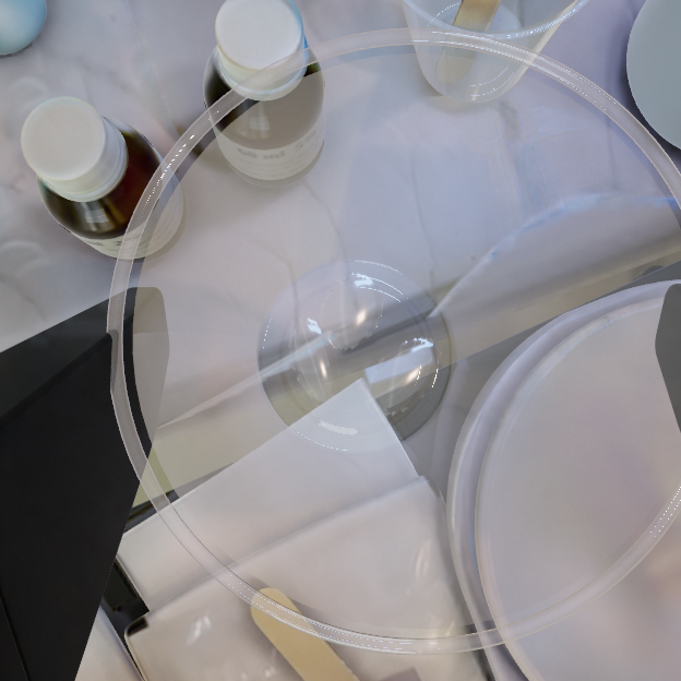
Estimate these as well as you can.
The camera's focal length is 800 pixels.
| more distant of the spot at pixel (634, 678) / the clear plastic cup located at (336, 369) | the spot at pixel (634, 678) |
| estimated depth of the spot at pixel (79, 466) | 0.083 metres |
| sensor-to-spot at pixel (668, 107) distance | 0.297 metres |
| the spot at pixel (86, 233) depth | 0.269 metres |
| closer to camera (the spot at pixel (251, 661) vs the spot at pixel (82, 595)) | the spot at pixel (82, 595) |
